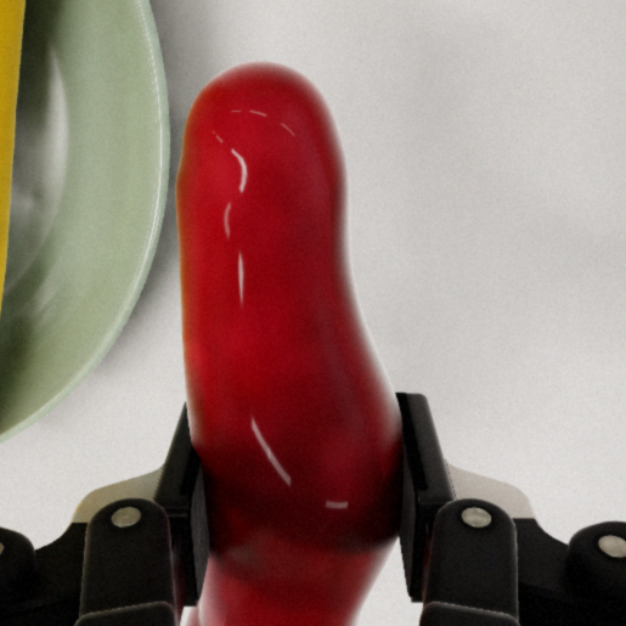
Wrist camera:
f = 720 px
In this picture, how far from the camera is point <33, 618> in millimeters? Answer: 99
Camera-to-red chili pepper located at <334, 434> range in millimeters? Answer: 116
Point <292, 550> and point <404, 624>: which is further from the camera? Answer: point <404, 624>
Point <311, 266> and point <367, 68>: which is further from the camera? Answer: point <367, 68>
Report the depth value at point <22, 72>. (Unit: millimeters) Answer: 186
